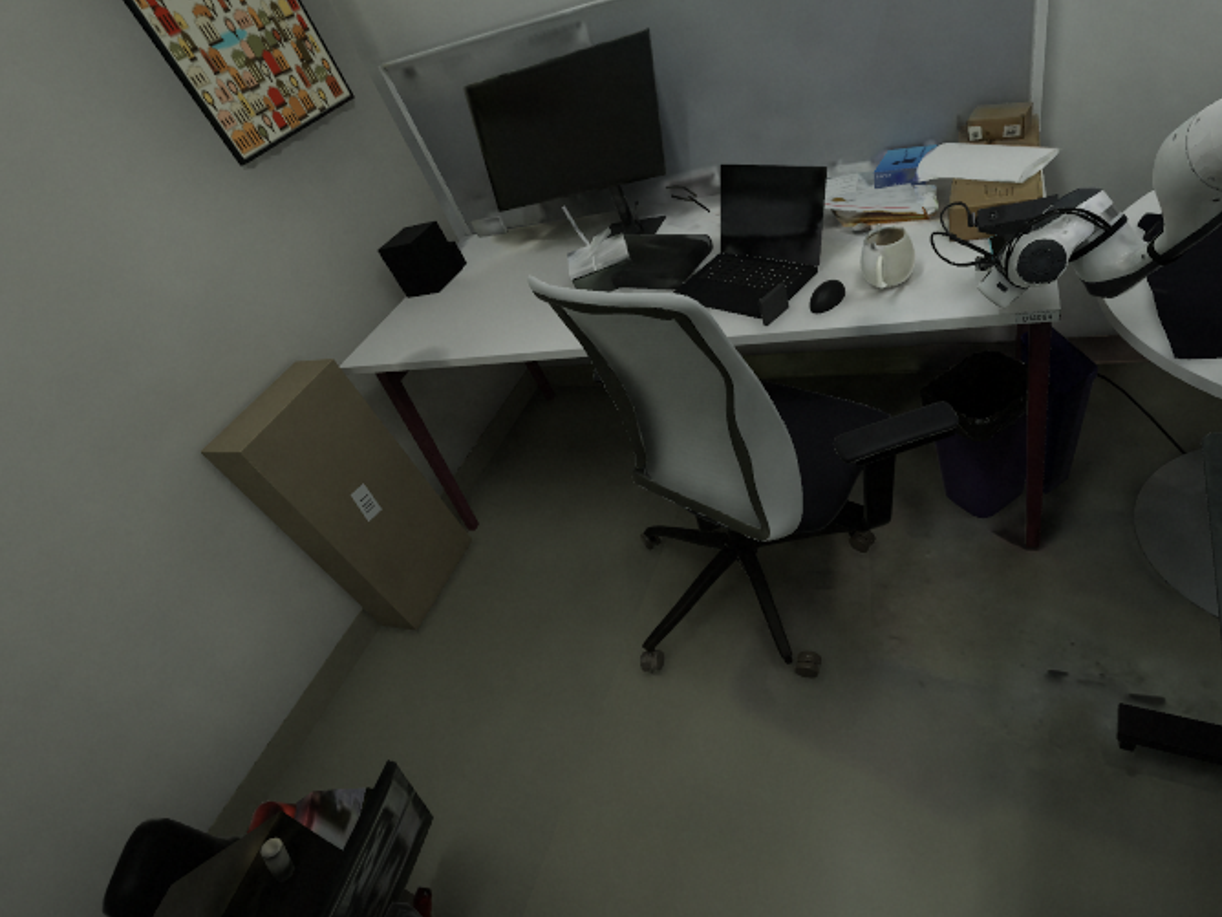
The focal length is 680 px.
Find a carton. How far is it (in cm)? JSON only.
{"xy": [317, 453], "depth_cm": 182.3}
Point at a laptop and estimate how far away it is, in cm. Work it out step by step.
Location: (765, 227)
Endpoints: (738, 314), (770, 165)
Span in pixels = sqrt((770 - 738)^2 + (314 - 165)^2) = 152 px
True span ≈ 36.9 cm
Depth = focal length * true span / span in pixels = 680 * 36.9 / 152 = 165.1 cm
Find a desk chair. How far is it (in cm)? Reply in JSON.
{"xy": [683, 423], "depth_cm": 139.8}
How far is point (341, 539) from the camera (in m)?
1.89
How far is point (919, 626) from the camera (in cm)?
169.3
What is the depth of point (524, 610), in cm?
209.0
